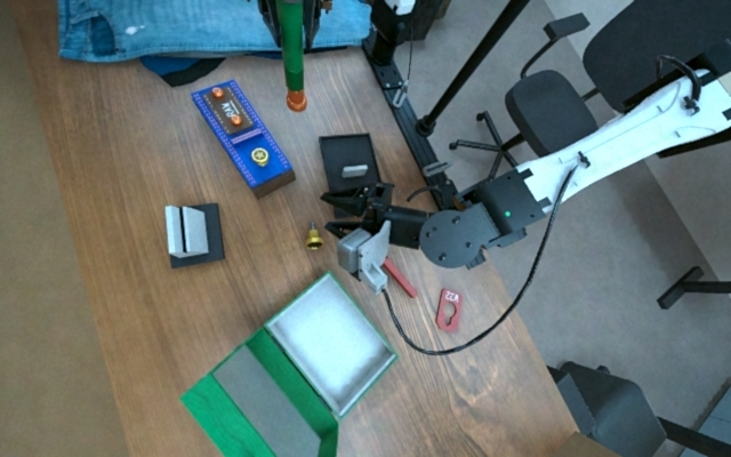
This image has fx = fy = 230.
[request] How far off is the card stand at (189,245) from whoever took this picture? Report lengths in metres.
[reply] About 0.417 m
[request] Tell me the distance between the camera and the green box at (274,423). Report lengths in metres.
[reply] About 0.345 m
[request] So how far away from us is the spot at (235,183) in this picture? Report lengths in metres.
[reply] About 0.512 m
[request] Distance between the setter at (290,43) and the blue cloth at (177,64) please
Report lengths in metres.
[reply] About 0.490 m
